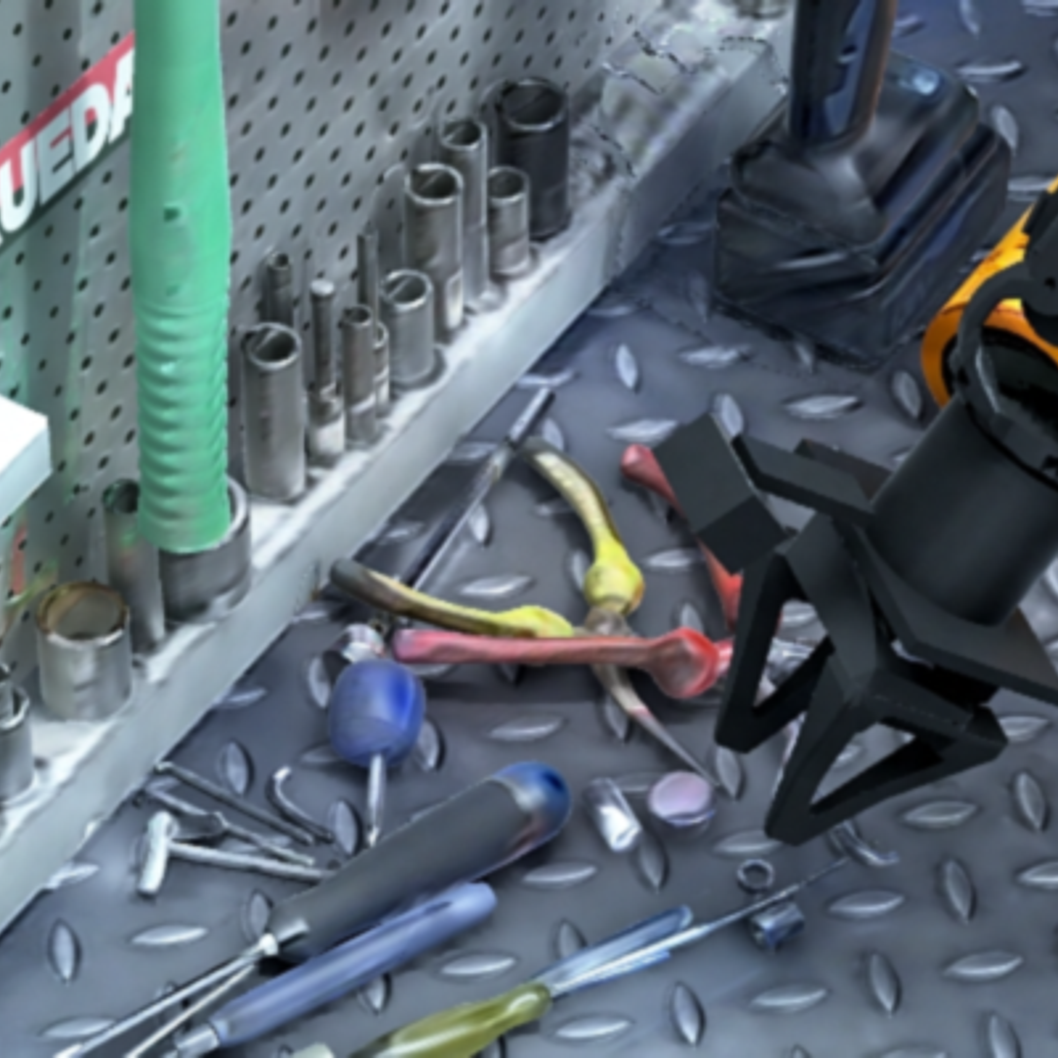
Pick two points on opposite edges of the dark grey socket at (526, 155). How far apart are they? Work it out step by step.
Physical size ≈ 2.7 cm
Edge pixels: (494, 154), (568, 157)
Size in pixels = √((568 - 494)² + (157 - 154)²) = 74 px
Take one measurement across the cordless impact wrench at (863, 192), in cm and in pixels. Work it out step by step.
Physical size ≈ 10.9 cm
Edge pixels: (805, 335), (917, 60)
Size in pixels = √((917 - 805)² + (335 - 60)²) = 297 px
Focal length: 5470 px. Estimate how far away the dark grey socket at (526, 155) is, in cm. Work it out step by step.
Depth = focal length × physical size / size in pixels = 5470 × 2.7 / 74 = 199.6 cm
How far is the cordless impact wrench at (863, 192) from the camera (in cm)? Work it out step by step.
Depth = focal length × physical size / size in pixels = 5470 × 10.9 / 297 = 200.8 cm
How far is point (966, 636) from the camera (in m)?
1.71
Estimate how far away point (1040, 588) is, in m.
1.94
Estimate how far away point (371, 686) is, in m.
1.87
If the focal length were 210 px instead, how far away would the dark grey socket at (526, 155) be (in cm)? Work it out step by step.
Depth = focal length × physical size / size in pixels = 210 × 2.7 / 74 = 7.7 cm
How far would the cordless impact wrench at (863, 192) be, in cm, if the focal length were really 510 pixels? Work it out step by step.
Depth = focal length × physical size / size in pixels = 510 × 10.9 / 297 = 18.7 cm
